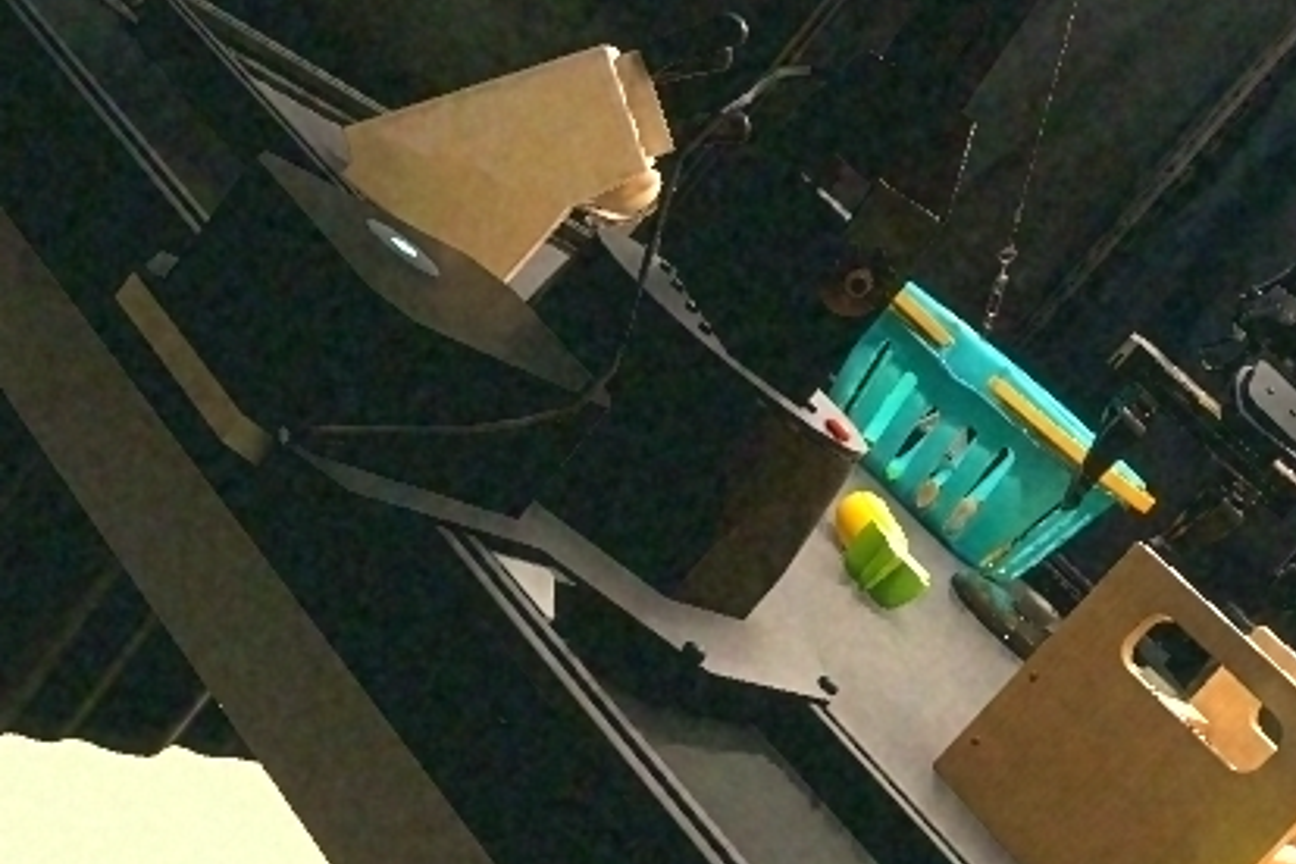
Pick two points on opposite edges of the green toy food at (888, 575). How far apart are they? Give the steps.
Real size ≈ 4.6 cm
Edges: (854, 541), (913, 600)
Size in the image = √((913 - 854)² + (600 - 541)²) = 83 px
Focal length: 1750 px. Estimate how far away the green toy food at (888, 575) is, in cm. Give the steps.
Depth = focal length · real size / size in the image = 1750 · 4.6 / 83 = 97.0 cm
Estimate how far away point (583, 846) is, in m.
0.443
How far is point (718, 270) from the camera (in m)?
0.619
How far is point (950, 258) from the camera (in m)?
1.571
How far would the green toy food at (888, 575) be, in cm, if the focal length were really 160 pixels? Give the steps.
Depth = focal length · real size / size in the image = 160 · 4.6 / 83 = 8.9 cm
